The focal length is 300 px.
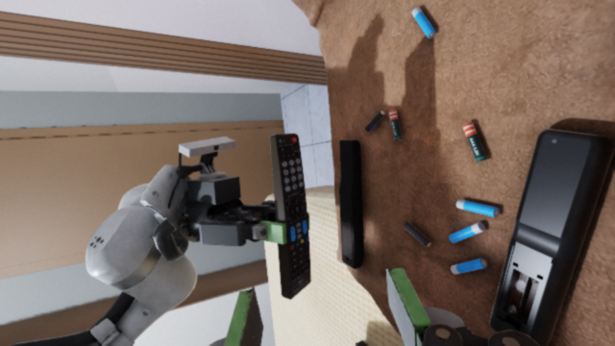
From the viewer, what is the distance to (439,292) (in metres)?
0.391

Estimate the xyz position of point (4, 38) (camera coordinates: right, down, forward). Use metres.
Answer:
(-1.056, -0.467, 1.039)

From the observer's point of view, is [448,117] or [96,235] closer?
[448,117]

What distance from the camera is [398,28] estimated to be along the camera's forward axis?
404 millimetres

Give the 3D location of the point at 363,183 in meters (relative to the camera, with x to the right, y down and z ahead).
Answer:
(0.096, 0.017, 0.510)

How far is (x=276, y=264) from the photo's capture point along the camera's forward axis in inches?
48.15

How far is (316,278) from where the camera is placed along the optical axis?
2.926ft

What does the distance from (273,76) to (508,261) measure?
1.495 metres

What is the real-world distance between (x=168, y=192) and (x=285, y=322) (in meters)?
0.971

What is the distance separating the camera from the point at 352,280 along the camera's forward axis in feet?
2.332

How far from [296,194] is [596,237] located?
0.279 meters

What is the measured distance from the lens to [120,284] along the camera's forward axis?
0.434 meters

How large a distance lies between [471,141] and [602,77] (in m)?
0.110

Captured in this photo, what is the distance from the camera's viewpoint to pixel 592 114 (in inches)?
9.31

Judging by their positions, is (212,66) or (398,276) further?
(212,66)

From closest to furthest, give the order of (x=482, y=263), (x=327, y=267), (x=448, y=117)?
1. (x=482, y=263)
2. (x=448, y=117)
3. (x=327, y=267)

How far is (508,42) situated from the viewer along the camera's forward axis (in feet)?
0.933
